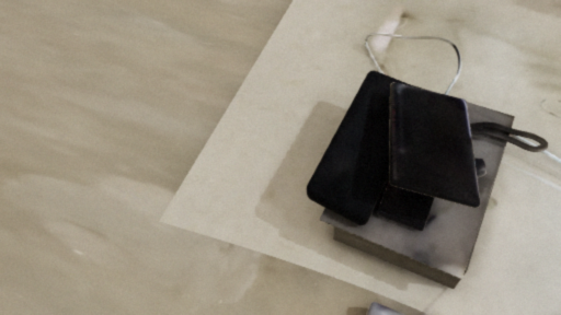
From where the picture was taken, the phone located at <438, 136> is about 20.0 inches away.
A string stretched from the phone located at <438, 136> to the spot at <366, 184> would measure 3.6 inches.
As the crow flies, the spot at <367, 143> to the spot at <426, 221> is 4.2 inches.
By my estimate, the spot at <367, 143> is 21.6 inches from the camera.
From where the picture was taken, the spot at <366, 184> is about 20.4 inches away.
The distance from the spot at <358, 176> to the spot at <458, 133> is 4.5 inches.
From the lens, the spot at <458, 133> is about 20.2 inches away.
The estimated depth of the spot at <426, 221> from the camera is 19.9 inches.
